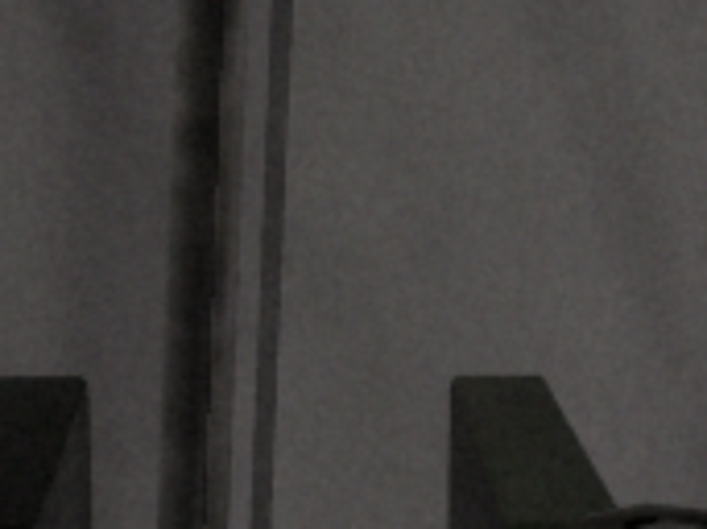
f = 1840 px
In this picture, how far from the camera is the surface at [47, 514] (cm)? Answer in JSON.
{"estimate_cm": 11.2}
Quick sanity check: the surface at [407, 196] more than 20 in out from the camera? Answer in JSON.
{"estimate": false}
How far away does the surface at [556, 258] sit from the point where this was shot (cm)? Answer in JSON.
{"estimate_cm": 34.4}
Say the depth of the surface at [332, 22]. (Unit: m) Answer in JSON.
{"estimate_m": 0.264}
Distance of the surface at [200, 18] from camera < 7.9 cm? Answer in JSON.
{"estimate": false}
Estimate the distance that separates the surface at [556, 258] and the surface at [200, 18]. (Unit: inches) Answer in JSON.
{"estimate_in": 6.8}
